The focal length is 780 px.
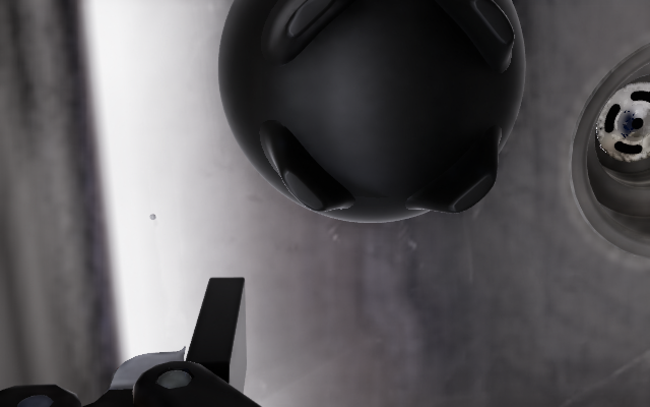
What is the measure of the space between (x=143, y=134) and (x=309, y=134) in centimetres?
8.4

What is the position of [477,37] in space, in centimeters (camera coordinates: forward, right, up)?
(25.8, 5.1, 5.5)

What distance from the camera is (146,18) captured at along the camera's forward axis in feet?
0.98

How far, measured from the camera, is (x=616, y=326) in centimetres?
36.2

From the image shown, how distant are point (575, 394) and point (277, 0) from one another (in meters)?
0.23

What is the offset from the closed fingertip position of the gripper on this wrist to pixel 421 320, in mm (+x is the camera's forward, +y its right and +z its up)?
(182, 18, -33)

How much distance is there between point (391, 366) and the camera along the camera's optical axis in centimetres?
36.1

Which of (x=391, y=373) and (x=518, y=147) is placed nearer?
(x=518, y=147)

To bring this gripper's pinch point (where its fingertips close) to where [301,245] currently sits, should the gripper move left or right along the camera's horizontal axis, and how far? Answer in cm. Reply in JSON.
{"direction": "left", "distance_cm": 3.6}

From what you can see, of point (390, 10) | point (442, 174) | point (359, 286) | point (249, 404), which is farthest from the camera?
point (359, 286)

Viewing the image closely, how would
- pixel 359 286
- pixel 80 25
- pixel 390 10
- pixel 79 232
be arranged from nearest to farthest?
pixel 390 10 < pixel 80 25 < pixel 79 232 < pixel 359 286

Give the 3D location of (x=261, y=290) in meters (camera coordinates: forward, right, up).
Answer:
(0.343, -0.028, -0.038)

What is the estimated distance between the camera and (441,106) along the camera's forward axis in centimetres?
26.2

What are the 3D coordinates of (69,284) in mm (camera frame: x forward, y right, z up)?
(327, -108, -34)

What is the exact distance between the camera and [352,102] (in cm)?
25.8

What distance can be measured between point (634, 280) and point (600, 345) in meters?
0.04

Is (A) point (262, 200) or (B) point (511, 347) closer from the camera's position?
(A) point (262, 200)

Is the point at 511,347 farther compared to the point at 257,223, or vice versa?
the point at 511,347

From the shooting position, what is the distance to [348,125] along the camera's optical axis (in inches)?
10.29

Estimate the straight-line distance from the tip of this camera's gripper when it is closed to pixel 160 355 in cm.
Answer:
6.9

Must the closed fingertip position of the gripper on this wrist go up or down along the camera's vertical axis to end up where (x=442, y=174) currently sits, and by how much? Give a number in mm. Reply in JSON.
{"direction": "up", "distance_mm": 31}

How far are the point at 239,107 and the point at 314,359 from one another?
0.13 meters

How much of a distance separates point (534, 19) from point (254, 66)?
119 millimetres

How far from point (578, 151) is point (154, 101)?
0.18 metres

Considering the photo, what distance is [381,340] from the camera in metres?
0.36

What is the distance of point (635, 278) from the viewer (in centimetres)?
35.6

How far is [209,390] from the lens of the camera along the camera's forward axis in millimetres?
109
